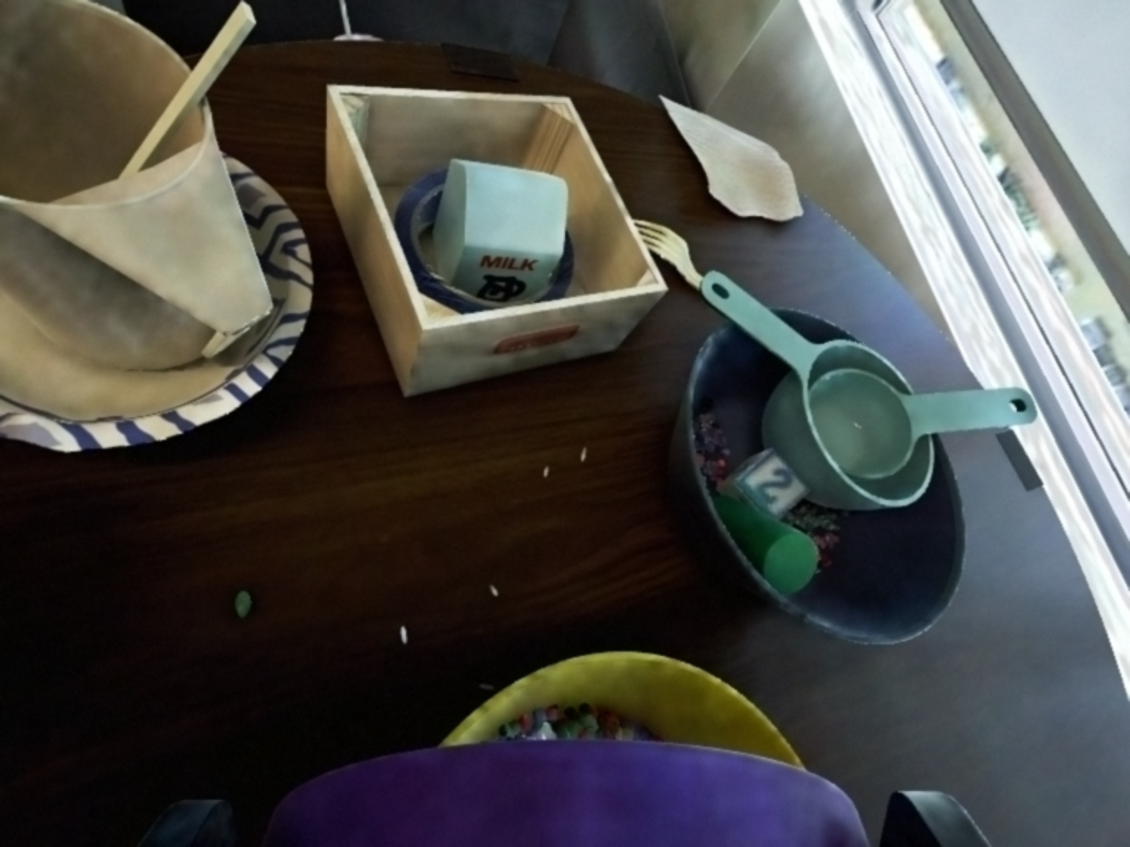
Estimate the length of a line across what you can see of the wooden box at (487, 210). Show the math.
Real span ≈ 14.6 cm
Opposite edges: (443, 91), (544, 365)
Span in the image = √((544 − 443)² + (365 − 91)²) = 292 px
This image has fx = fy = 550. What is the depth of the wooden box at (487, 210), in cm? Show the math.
Depth = focal length × real span ÷ span in the image = 550 × 14.6 ÷ 292 = 27.5 cm
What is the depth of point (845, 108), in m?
1.005
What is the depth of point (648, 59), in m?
1.040
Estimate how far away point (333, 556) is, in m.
0.233
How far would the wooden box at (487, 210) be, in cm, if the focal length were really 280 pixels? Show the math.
Depth = focal length × real span ÷ span in the image = 280 × 14.6 ÷ 292 = 14.0 cm
